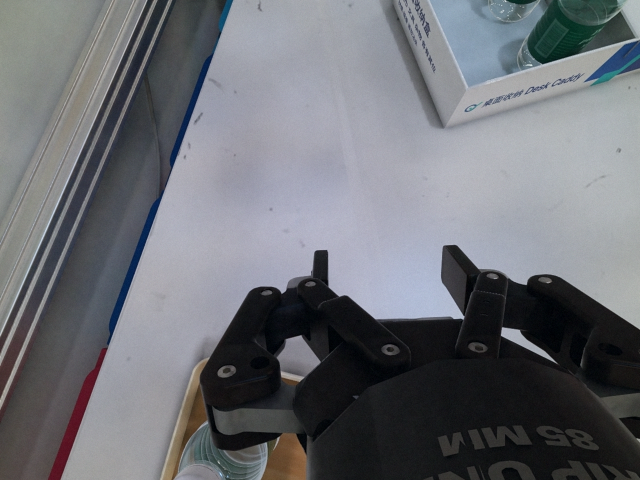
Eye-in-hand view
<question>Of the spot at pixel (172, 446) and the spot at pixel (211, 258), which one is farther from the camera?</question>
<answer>spot at pixel (211, 258)</answer>
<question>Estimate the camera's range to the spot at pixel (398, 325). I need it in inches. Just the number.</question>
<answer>5.3</answer>
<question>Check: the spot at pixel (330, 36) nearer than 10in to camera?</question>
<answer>No.</answer>
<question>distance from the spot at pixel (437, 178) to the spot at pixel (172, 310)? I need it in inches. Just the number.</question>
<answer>13.8</answer>
